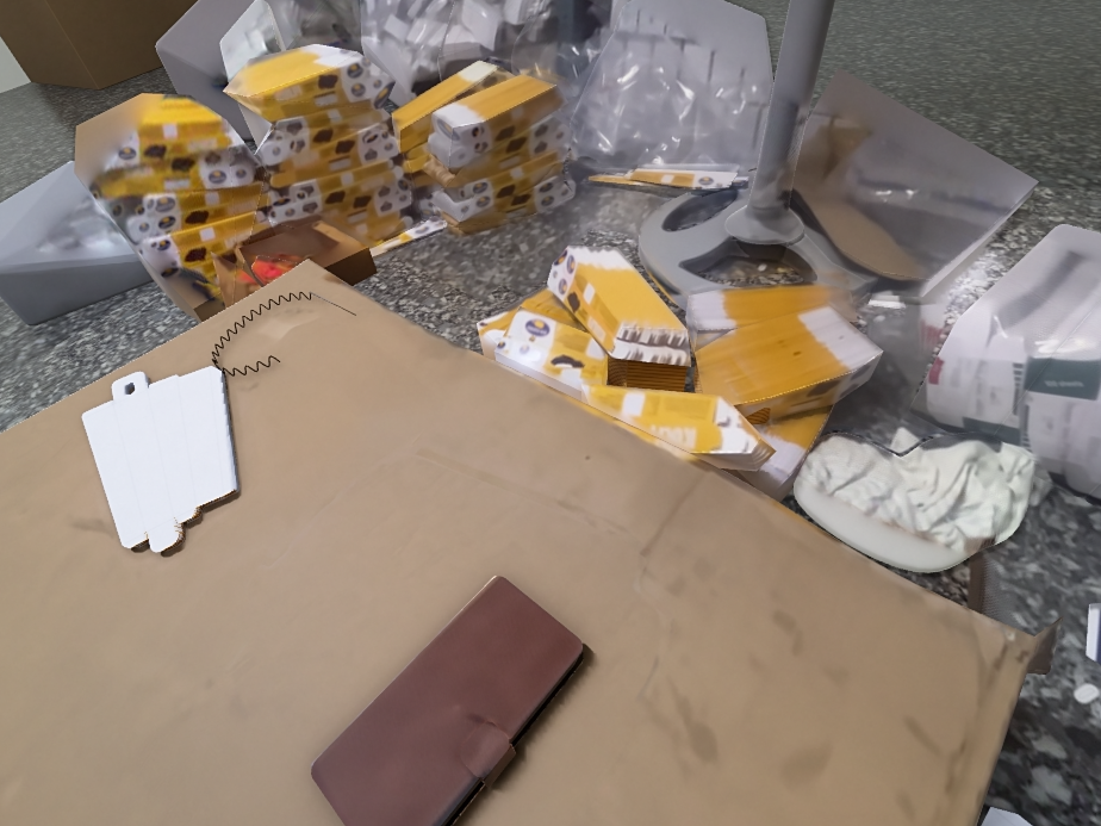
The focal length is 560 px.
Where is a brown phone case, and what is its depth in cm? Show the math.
Location: (437, 744)
Opposite edges: (391, 681), (499, 774)
Apparent size = sqrt((499 - 391)**2 + (774 - 681)**2) = 143 px
True size ~ 8.8 cm
Depth = focal length * true size / apparent size = 560 * 8.8 / 143 = 34.5 cm
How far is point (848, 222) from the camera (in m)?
0.878
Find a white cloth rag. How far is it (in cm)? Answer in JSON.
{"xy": [877, 491], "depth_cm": 59.2}
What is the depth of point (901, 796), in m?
0.302
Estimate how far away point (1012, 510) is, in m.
0.566
